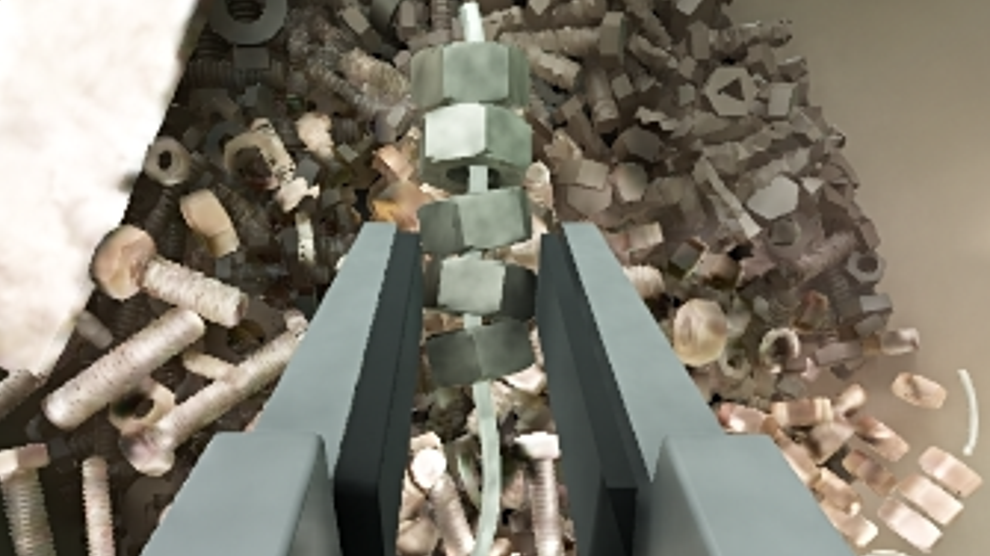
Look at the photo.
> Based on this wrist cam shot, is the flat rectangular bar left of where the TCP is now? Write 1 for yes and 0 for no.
1
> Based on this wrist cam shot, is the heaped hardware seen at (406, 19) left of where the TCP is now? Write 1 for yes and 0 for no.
1
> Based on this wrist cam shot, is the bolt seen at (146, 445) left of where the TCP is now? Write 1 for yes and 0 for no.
1
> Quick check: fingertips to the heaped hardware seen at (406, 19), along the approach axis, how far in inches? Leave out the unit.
5.2
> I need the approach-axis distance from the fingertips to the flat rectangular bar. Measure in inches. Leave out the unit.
3.2
